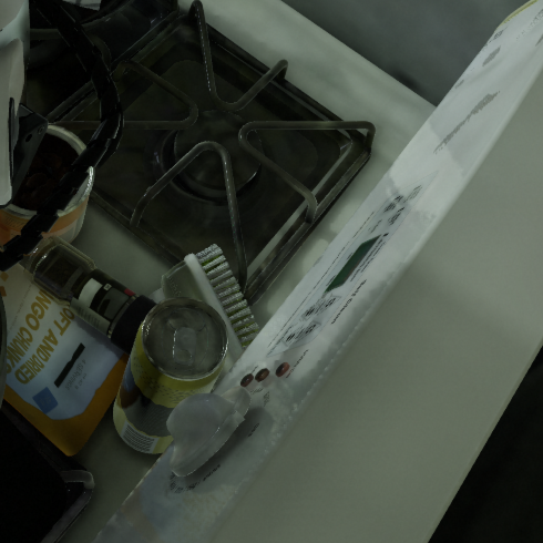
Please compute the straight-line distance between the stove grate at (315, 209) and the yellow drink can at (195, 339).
24.6 cm
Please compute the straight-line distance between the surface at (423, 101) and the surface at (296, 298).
36.6 cm
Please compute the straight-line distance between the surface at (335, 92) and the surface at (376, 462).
51.9 cm
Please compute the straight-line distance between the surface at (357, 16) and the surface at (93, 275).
39.2 cm
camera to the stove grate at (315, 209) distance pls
80.9 cm
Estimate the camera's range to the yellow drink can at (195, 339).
59.6 cm
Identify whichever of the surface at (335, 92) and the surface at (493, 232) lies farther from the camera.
The surface at (335, 92)
